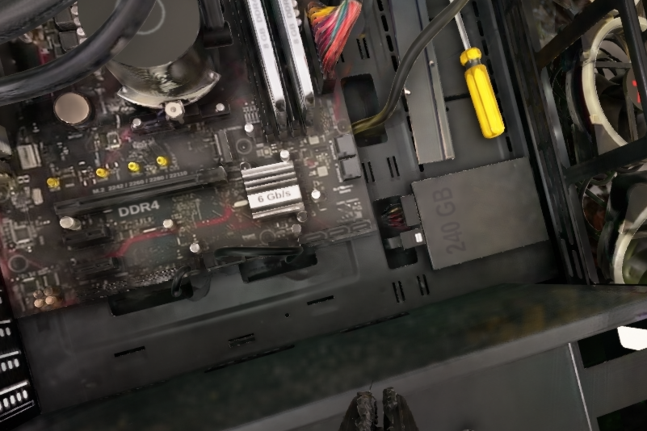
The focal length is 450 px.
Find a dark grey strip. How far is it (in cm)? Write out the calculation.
Position in the image: (430, 113)
Edges: (407, 105), (444, 98)
Size in pixels = √((444 − 407)² + (105 − 98)²) = 38 px
Actual size ≈ 2.9 cm
Distance from the camera = focal length × actual size ÷ size in pixels = 450 × 2.9 ÷ 38 = 34.3 cm
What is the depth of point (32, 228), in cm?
29.6
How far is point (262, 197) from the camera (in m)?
0.312
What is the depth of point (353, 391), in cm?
16.4
